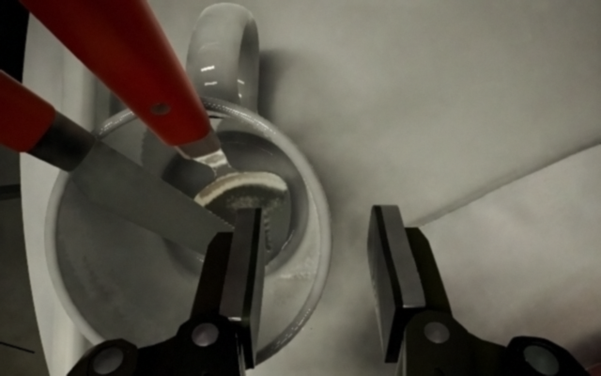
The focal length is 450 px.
### Would a move to the left bring the gripper in line with the knife?
Yes.

### For this frame, decide whether the end effector is aligned with the surface at (456, 120) to within 4 cm.
No.

### Where is the surface at (262, 33) left-right relative to the gripper fingers, and how far? In centimetres, please. Just the number. Use signs: + is right.
-2.3

### So how far away from us is the surface at (262, 33) in this picture? In centimetres, please. Just the number.
21.7

